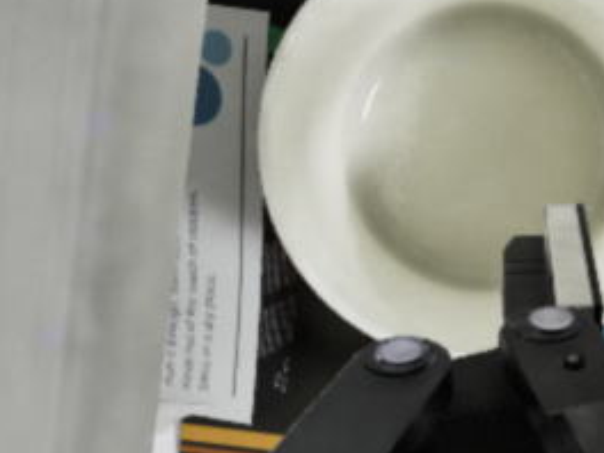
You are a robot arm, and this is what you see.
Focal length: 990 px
Estimate how far from the lens the point at <367, 364> is.
Answer:
Roughly 11.4 centimeters.
Estimate how far from the lens the point at <293, 287> is.
Answer:
Roughly 29.8 centimeters.
Estimate how far from the lens the point at <527, 280> is.
Answer:
Roughly 14.0 centimeters.
Estimate how far from the lens the point at <360, 337> is.
Answer:
Roughly 30.6 centimeters.
Estimate how far from the lens the point at <227, 156> is.
Answer:
Roughly 27.1 centimeters.
Estimate how far from the lens the point at <266, 108> is.
Answer:
Roughly 20.8 centimeters.
